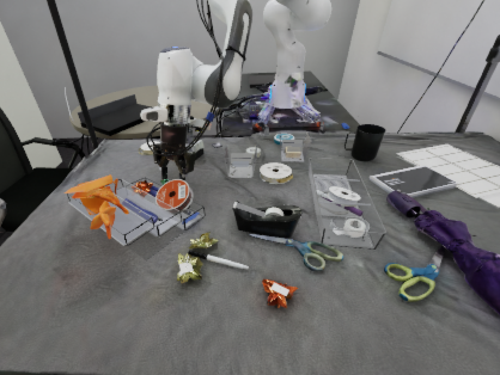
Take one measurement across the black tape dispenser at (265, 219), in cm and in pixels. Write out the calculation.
Actual span ≈ 14.8 cm
Endpoints: (234, 217), (298, 222)
Span in the image = √((298 − 234)² + (222 − 217)²) = 64 px
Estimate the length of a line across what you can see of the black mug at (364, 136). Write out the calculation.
Actual span ≈ 12.7 cm
Endpoints: (356, 159), (369, 124)
Span in the image = √((369 − 356)² + (159 − 124)²) = 37 px
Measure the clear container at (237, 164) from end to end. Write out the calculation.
Actual span ≈ 9.3 cm
Endpoints: (225, 161), (255, 161)
Span in the image = 255 − 225 = 30 px
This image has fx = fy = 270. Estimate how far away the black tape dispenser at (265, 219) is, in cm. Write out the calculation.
Distance = focal length × actual span / span in the image = 270 × 14.8 / 64 = 62.4 cm
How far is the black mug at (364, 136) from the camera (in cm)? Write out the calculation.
Distance = focal length × actual span / span in the image = 270 × 12.7 / 37 = 92.7 cm
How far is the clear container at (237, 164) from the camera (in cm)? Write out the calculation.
Distance = focal length × actual span / span in the image = 270 × 9.3 / 30 = 83.7 cm
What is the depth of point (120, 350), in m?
0.457
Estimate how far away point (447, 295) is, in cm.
50.7
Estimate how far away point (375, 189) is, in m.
0.790
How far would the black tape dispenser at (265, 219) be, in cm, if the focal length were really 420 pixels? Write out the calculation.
Distance = focal length × actual span / span in the image = 420 × 14.8 / 64 = 97.1 cm
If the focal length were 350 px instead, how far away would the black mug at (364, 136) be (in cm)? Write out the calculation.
Distance = focal length × actual span / span in the image = 350 × 12.7 / 37 = 120.1 cm
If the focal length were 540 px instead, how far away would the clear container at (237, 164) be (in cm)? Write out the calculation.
Distance = focal length × actual span / span in the image = 540 × 9.3 / 30 = 167.4 cm
